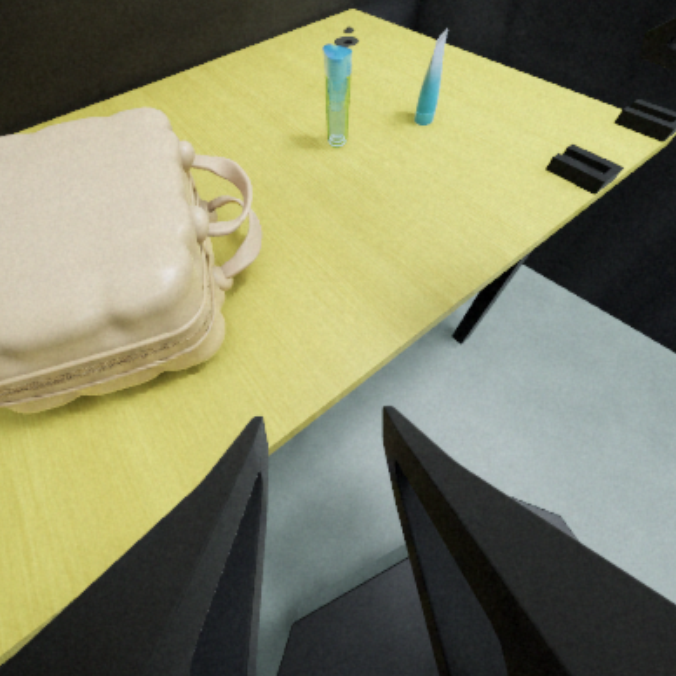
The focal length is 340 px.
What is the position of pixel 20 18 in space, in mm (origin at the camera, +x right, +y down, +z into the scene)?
(-489, -493, 423)

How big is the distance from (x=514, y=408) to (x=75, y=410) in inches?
44.13

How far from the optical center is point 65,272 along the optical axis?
244mm

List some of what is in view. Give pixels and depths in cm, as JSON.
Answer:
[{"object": "beige hard shell suitcase", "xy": [67, 225], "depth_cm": 26.5}]

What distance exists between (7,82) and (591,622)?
87.7 centimetres

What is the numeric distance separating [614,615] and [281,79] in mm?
851

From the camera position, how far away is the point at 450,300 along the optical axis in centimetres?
41.2

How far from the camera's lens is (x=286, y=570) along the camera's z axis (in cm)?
93.0

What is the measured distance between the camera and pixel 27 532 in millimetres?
297

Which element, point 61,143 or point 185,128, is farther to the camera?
point 185,128

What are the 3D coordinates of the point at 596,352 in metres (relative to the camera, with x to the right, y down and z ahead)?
(0.821, 0.027, 1.217)

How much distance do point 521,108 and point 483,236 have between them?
13.04 inches

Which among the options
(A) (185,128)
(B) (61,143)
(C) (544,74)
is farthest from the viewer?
(C) (544,74)

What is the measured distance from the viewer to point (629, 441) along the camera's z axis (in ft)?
3.60

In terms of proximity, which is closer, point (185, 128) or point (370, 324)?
point (370, 324)

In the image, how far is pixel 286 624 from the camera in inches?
34.91

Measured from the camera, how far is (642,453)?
108.4cm

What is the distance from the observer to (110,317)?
0.25m
